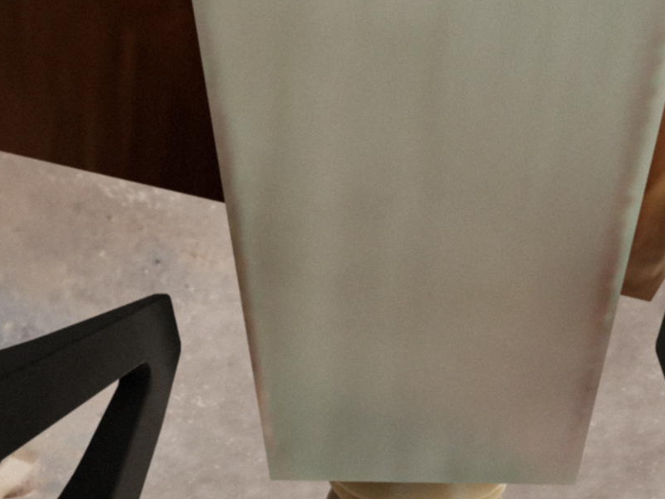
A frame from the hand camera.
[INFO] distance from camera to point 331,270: 10 centimeters
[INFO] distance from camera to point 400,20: 8 centimeters
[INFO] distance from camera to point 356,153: 9 centimeters
